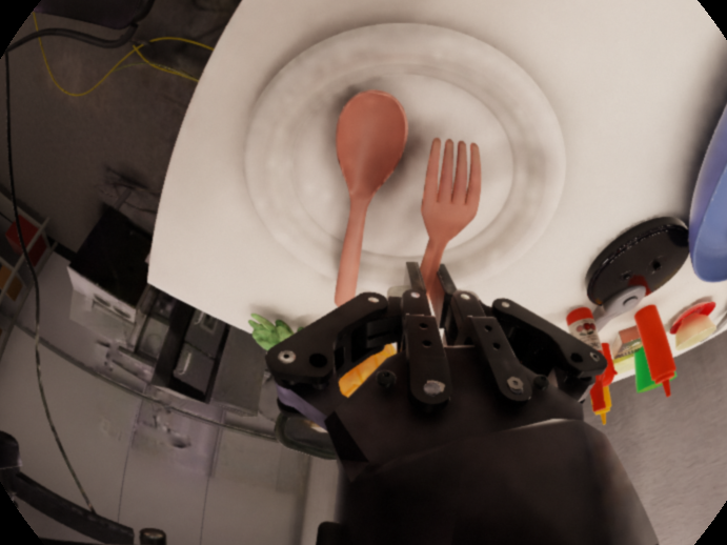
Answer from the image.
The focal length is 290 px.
The small cream bowl at 695,325 is the target. How far do I shift sideways and vertically to align?
A) left by 43 centimetres; up by 9 centimetres B) right by 43 centimetres; up by 9 centimetres C) left by 43 centimetres; down by 9 centimetres D) right by 43 centimetres; down by 9 centimetres
D)
The small printed carton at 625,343 is the target. How far do I shift sideways and vertically to align?
A) right by 31 centimetres; down by 14 centimetres B) left by 31 centimetres; up by 14 centimetres C) left by 31 centimetres; down by 14 centimetres D) right by 31 centimetres; up by 14 centimetres
A)
The red ketchup bottle at 650,345 is the target. How far do I shift sideways and vertically to align?
A) right by 29 centimetres; down by 10 centimetres B) left by 29 centimetres; down by 10 centimetres C) right by 29 centimetres; up by 10 centimetres D) left by 29 centimetres; up by 10 centimetres
A)
How far should the end effector advance along its axis to be level with the small printed carton?
A) 12 centimetres B) 7 centimetres
B)
would 1 centimetre of forward travel leave the gripper short of the small cream bowl at 695,325
A) Yes B) No
A)
